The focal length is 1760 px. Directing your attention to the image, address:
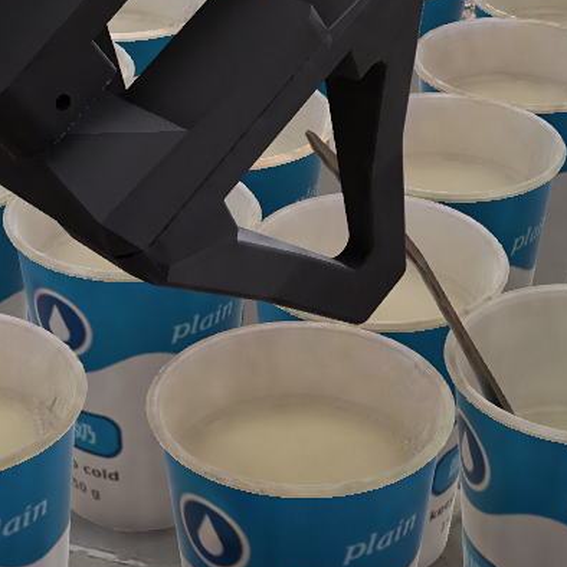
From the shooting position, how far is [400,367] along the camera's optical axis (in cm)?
42.6

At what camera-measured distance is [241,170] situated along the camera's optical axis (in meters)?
0.26

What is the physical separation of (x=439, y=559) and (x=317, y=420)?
0.09 meters

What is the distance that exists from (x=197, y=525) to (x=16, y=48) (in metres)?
0.18

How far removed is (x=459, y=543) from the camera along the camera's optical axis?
0.51m

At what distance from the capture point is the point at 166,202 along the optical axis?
0.821 feet

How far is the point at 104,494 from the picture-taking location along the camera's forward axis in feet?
1.65

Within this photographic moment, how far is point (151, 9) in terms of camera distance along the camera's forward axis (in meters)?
0.66

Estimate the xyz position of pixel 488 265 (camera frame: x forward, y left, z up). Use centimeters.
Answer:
(47.3, -5.5, 0.5)

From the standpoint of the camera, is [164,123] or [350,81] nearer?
[164,123]

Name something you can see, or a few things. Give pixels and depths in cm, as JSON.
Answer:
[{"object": "open cup", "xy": [261, 465], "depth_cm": 42.0}]

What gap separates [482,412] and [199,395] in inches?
2.75

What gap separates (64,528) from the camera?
0.42 metres

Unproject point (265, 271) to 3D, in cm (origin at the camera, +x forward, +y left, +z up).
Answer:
(28.5, 0.3, 0.2)

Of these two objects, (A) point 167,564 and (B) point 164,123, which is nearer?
(B) point 164,123

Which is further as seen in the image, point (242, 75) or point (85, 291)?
point (85, 291)

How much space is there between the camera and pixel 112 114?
0.26m

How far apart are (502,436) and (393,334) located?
44 mm
